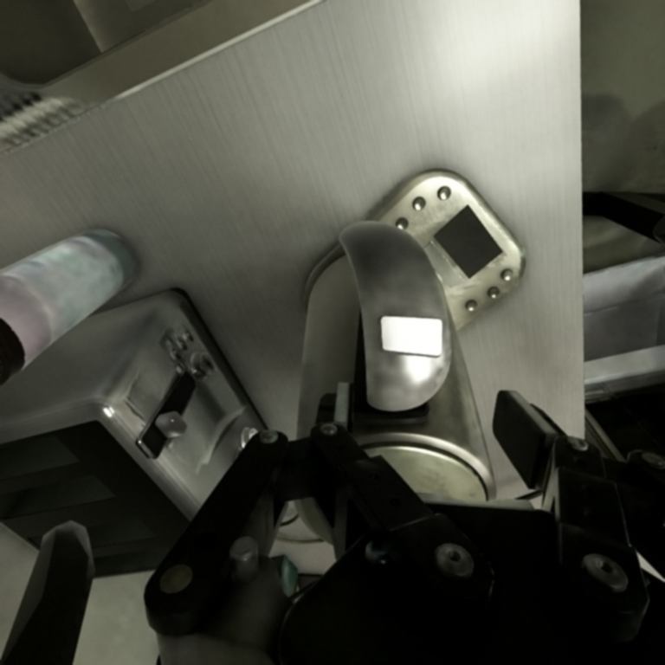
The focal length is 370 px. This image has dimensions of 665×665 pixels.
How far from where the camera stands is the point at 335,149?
33.9cm

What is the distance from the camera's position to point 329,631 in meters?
0.06

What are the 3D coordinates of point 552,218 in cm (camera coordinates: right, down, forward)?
(21.4, -11.1, 36.0)

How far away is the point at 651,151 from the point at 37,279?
154.2 cm

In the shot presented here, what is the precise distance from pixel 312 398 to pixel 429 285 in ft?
0.35

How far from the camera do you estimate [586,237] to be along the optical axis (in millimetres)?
1261

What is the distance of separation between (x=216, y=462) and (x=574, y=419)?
18.05 inches

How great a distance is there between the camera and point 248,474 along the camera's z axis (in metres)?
0.10

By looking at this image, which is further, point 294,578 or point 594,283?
point 594,283

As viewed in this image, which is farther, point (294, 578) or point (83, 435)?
point (294, 578)

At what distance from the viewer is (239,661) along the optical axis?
0.212 feet

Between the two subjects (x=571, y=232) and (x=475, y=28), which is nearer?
(x=475, y=28)

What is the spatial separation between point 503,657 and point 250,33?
1.273ft

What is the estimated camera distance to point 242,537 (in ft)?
0.26

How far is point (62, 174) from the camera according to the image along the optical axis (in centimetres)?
36.5

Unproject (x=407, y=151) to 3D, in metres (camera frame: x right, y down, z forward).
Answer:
(0.068, -0.165, 0.337)

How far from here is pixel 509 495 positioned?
58.2 centimetres
